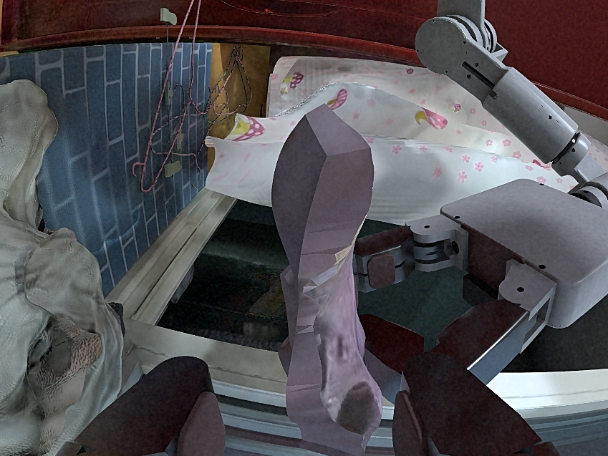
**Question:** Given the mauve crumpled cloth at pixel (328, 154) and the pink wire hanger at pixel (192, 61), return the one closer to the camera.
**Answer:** The closer one is the mauve crumpled cloth.

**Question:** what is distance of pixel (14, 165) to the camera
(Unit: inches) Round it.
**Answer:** Roughly 8 inches from the viewpoint.

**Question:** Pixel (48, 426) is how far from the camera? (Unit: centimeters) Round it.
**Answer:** Close to 18 centimeters.

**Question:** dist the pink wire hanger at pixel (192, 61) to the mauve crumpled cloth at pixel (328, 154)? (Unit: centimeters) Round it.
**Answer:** About 58 centimeters, straight-line.

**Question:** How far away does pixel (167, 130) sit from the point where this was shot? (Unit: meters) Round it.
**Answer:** 0.56 meters or so.

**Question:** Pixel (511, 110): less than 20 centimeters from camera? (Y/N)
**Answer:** N

